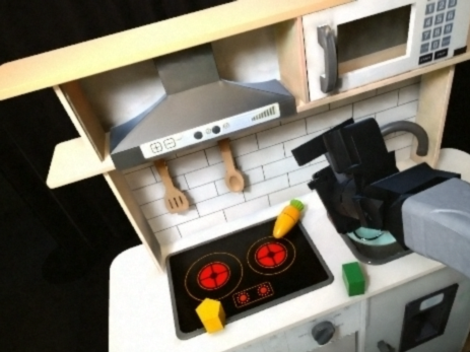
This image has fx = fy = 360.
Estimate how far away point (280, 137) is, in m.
0.686
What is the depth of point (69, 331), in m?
1.297
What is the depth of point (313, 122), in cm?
68.8
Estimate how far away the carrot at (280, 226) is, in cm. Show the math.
Actual size ≈ 4.8 cm
Edge pixels: (274, 235), (289, 216)
Size in pixels = sqrt((289 - 274)^2 + (235 - 216)^2) = 24 px
Distance = focal length * actual size / size in pixels = 360 * 4.8 / 24 = 72.0 cm
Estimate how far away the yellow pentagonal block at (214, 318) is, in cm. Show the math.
Actual size ≈ 5.4 cm
Edge pixels: (205, 300), (220, 330)
Size in pixels = sqrt((220 - 205)^2 + (330 - 300)^2) = 34 px
Distance = focal length * actual size / size in pixels = 360 * 5.4 / 34 = 57.2 cm
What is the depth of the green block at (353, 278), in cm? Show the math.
Actual size ≈ 5.4 cm
Edge pixels: (348, 262), (359, 295)
Size in pixels = sqrt((359 - 348)^2 + (295 - 262)^2) = 35 px
Distance = focal length * actual size / size in pixels = 360 * 5.4 / 35 = 55.5 cm
